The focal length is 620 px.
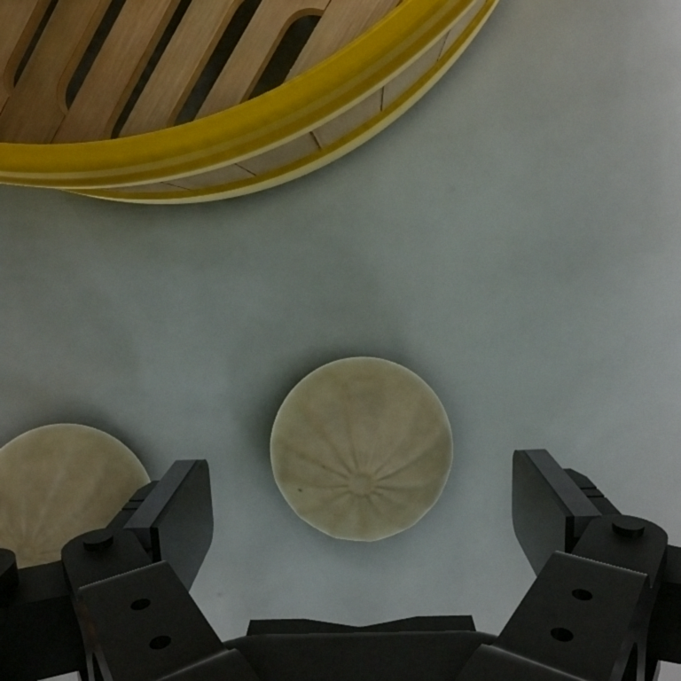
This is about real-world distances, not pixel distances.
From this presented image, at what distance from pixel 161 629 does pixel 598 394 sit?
0.502 ft

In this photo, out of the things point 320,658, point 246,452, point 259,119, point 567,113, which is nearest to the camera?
point 320,658

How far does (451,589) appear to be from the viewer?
0.202 meters

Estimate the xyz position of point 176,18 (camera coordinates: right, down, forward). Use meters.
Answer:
(-0.046, -0.090, 0.172)

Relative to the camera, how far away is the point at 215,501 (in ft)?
0.654

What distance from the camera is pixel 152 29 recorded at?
147mm

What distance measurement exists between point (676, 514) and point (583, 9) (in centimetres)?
15.3

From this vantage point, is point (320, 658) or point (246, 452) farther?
point (246, 452)

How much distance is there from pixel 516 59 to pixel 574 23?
1.8cm

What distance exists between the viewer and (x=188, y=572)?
0.130m

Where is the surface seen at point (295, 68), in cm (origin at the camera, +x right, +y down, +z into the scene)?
(-1.1, -6.5, 14.7)

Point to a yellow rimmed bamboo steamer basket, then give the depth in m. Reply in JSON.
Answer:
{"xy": [410, 43], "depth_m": 0.112}

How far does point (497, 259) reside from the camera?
0.181 metres

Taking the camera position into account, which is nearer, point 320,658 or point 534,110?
point 320,658

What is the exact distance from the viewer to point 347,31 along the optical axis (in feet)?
0.477

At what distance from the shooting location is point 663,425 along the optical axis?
7.44 inches

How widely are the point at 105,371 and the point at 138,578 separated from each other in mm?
119

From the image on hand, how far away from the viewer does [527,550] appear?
0.137m
